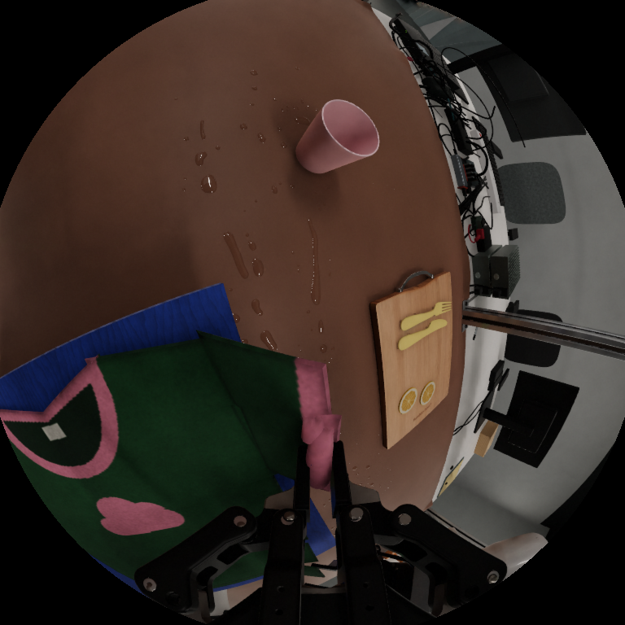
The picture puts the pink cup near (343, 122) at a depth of 20.8 centimeters.
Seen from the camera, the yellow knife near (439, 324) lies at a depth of 41.3 centimeters.
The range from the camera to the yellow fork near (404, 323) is 34.8 centimeters.
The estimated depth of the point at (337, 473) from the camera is 8.2 centimeters.
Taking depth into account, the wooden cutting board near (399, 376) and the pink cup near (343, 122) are 40.4 centimeters apart.
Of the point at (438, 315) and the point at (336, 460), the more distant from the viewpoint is the point at (438, 315).
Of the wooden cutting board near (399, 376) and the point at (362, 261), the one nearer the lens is the point at (362, 261).
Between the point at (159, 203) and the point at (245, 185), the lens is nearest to the point at (159, 203).
